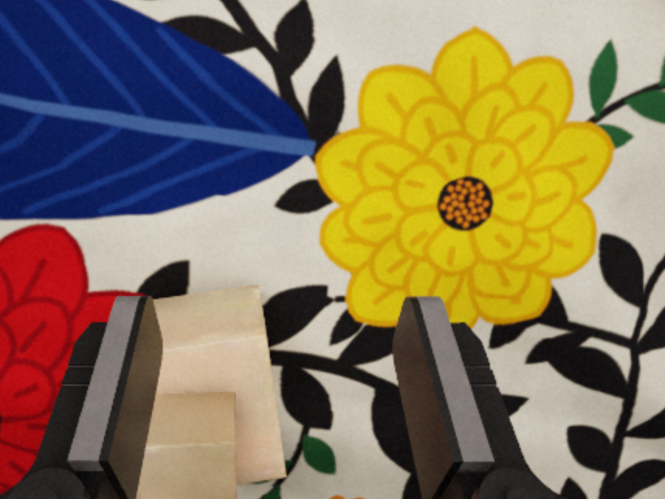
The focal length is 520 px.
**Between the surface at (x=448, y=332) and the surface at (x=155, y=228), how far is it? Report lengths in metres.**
Around 0.149 m

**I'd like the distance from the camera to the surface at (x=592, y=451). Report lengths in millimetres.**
Around 286 mm

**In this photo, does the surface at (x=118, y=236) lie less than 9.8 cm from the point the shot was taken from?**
No

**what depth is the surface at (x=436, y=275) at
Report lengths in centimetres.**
Around 24.1 cm

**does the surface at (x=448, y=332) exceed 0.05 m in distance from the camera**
Yes

